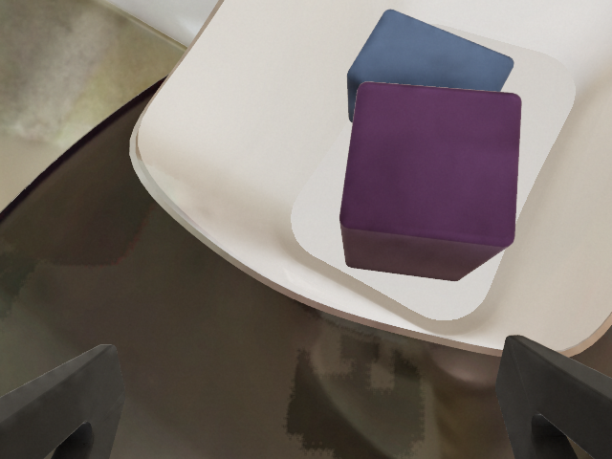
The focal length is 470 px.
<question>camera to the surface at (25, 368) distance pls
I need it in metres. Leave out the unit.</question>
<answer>0.267</answer>
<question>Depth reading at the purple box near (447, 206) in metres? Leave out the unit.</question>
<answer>0.167</answer>
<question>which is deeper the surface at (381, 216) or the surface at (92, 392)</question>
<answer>surface at (381, 216)</answer>
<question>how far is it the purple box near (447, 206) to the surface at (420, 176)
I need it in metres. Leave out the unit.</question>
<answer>0.014</answer>
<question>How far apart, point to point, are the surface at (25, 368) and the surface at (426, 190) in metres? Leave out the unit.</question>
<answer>0.242</answer>
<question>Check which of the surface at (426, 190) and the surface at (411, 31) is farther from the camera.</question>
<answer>surface at (411, 31)</answer>
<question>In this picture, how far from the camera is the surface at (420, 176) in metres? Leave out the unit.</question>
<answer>0.171</answer>
